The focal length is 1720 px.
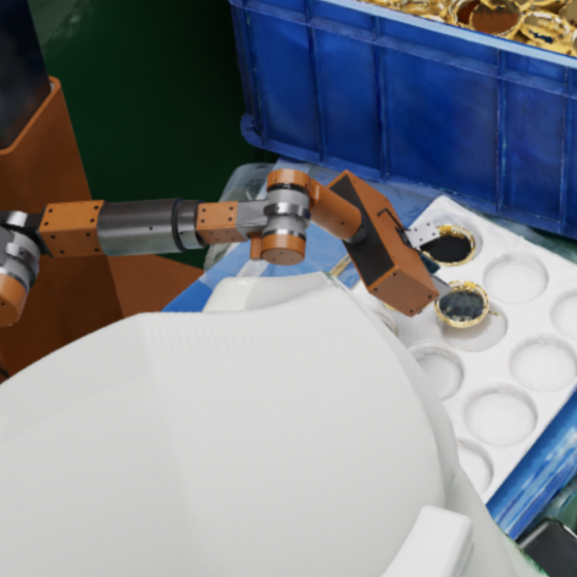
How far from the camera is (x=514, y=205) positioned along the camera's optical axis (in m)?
2.178

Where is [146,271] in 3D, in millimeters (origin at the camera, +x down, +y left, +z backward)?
(-28, 229, -2823)

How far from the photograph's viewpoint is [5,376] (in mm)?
2721

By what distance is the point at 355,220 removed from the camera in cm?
186.9

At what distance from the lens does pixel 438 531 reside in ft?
4.415

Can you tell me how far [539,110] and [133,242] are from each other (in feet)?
1.726

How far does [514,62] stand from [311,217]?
332 mm

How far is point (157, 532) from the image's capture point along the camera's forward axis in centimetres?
131.2

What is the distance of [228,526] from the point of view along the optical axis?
4.286ft

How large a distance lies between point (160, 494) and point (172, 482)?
13 millimetres

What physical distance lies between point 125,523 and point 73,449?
0.084 m

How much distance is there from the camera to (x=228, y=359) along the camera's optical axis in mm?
1405

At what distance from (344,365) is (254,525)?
0.568 feet

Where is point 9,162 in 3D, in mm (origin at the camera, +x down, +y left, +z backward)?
(-155, 343, -2144)

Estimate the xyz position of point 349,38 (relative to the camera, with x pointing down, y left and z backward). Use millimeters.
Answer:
(-303, -73, -2070)

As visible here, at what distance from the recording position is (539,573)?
1712 millimetres

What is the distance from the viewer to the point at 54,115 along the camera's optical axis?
2.202 meters
